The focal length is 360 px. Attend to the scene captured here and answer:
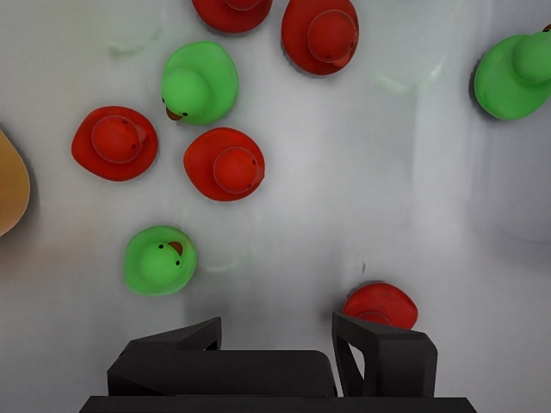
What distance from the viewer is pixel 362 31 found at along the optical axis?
0.759ft

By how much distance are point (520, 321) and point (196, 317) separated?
244 millimetres

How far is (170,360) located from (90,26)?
0.220m

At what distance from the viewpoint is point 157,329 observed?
26.9 centimetres

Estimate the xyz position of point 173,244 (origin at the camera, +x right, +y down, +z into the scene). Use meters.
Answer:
(-0.065, 0.024, 0.225)

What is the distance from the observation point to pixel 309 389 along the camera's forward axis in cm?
10.0

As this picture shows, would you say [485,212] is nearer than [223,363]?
No

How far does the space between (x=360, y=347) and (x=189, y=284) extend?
156mm

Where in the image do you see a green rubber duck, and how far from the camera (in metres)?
(161, 261), 0.216 metres

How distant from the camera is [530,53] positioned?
0.655ft

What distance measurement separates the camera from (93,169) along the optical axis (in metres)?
0.228

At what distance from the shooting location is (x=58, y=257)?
25.9 cm

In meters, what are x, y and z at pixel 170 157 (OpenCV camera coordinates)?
(-0.072, -0.034, 0.246)

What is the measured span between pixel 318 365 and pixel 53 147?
9.10 inches

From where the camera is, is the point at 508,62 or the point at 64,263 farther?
the point at 64,263

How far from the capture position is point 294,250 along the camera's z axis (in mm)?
258

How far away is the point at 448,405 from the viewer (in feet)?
0.306

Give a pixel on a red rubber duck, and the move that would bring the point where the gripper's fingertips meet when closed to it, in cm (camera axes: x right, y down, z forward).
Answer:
(118, 148), offset (-9.1, -9.9, 0.7)
